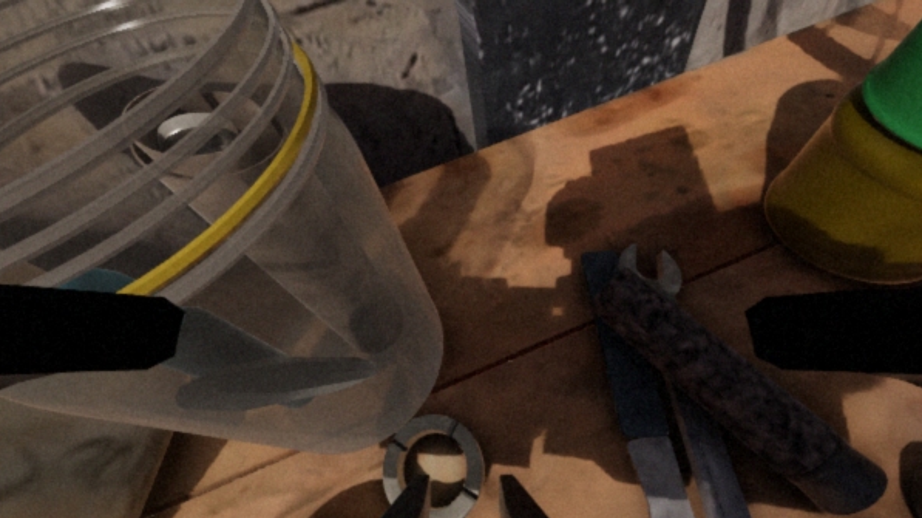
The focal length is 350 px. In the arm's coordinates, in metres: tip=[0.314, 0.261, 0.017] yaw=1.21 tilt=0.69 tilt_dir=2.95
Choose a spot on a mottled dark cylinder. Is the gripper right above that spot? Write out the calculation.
Mottled dark cylinder: pixel (650, 317)
Spot straight below the gripper: (475, 489)
Offset right in the image: about 0.070 m
Offset up in the image: about 0.055 m
Image right, in the arm's axes = (cos(yaw), sin(yaw)) = (cos(1.21), sin(1.21)) = (0.353, 0.936)
Image up, in the arm's axes = (-sin(yaw), cos(yaw)) = (-0.936, 0.353)
Move = offset right * image right + offset up * image up = 0.070 * (0.353, 0.936) + 0.055 * (-0.936, 0.353) = (-0.027, 0.085) m
Goal = tip + move = (0.314, 0.261) + (-0.027, 0.085) = (0.287, 0.346) m
Length of the move = sqrt((-0.027)^2 + 0.085^2) = 0.089 m
Lined up (within 0.02 m)? 0.089 >= 0.02, so no
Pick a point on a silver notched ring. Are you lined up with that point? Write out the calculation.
Silver notched ring: pixel (434, 421)
Spot straight below the gripper: (475, 489)
Offset right in the image: about -0.016 m
Offset up in the image: about 0.024 m
Image right, in the arm's axes = (cos(yaw), sin(yaw)) = (cos(1.21), sin(1.21)) = (0.353, 0.936)
Image up, in the arm's axes = (-sin(yaw), cos(yaw)) = (-0.936, 0.353)
Move = offset right * image right + offset up * image up = -0.016 * (0.353, 0.936) + 0.024 * (-0.936, 0.353) = (-0.028, -0.007) m
Goal = tip + move = (0.314, 0.261) + (-0.028, -0.007) = (0.286, 0.254) m
Length of the move = sqrt((-0.028)^2 + (-0.007)^2) = 0.029 m
Lined up (within 0.02 m)? 0.029 >= 0.02, so no
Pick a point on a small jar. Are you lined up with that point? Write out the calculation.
Small jar: pixel (830, 197)
Spot straight below the gripper: (475, 489)
Offset right in the image: about 0.154 m
Offset up in the image: about 0.105 m
Image right, in the arm's axes = (cos(yaw), sin(yaw)) = (cos(1.21), sin(1.21)) = (0.353, 0.936)
Image up, in the arm's axes = (-sin(yaw), cos(yaw)) = (-0.936, 0.353)
Move = offset right * image right + offset up * image up = 0.154 * (0.353, 0.936) + 0.105 * (-0.936, 0.353) = (-0.044, 0.181) m
Goal = tip + move = (0.314, 0.261) + (-0.044, 0.181) = (0.270, 0.442) m
Length of the move = sqrt((-0.044)^2 + 0.181^2) = 0.186 m
Lined up (within 0.02 m)? 0.186 >= 0.02, so no
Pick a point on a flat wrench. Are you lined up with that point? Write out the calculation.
Flat wrench: pixel (641, 418)
Spot straight below the gripper: (475, 489)
Offset right in the image: about 0.068 m
Offset up in the image: about 0.024 m
Image right, in the arm's axes = (cos(yaw), sin(yaw)) = (cos(1.21), sin(1.21)) = (0.353, 0.936)
Image up, in the arm's axes = (-sin(yaw), cos(yaw)) = (-0.936, 0.353)
Move = offset right * image right + offset up * image up = 0.068 * (0.353, 0.936) + 0.024 * (-0.936, 0.353) = (0.002, 0.072) m
Goal = tip + move = (0.314, 0.261) + (0.002, 0.072) = (0.316, 0.333) m
Length of the move = sqrt(0.002^2 + 0.072^2) = 0.072 m
Lined up (within 0.02 m)? 0.072 >= 0.02, so no
